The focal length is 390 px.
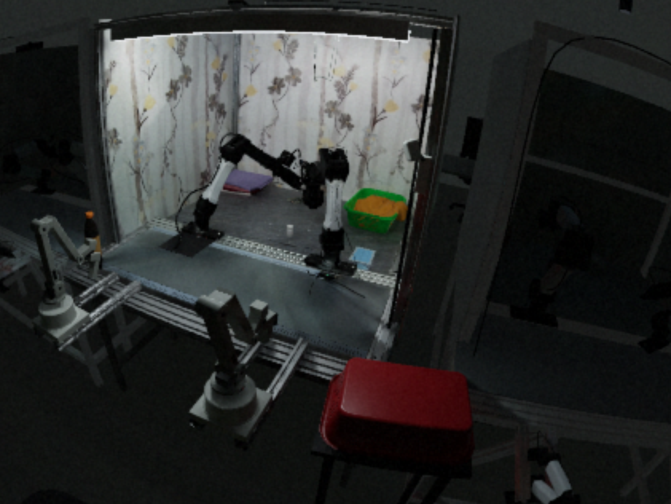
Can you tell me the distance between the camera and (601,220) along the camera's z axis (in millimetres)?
1811

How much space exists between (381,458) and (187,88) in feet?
5.991

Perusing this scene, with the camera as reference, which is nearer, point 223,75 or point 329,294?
point 329,294

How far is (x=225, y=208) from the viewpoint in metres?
1.960

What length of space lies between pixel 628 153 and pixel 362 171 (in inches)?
59.75

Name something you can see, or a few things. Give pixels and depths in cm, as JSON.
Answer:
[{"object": "green basket", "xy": [383, 225], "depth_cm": 182.7}]

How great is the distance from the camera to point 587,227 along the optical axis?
6.086 ft

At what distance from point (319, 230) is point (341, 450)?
116.7 cm

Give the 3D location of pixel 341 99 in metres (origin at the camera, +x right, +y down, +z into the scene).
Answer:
(0.040, -0.836, 2.025)

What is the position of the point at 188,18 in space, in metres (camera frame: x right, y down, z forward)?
(-0.438, -0.708, 0.969)

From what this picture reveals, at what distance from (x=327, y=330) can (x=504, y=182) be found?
0.684 metres

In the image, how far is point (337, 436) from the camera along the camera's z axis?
811 mm

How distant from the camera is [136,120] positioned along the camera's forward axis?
4.866 feet

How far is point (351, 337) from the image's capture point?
1173 millimetres

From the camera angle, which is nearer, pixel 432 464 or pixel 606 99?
pixel 432 464

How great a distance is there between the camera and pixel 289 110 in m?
2.139

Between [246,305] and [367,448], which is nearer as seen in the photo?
[367,448]

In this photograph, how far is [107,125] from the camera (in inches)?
52.29
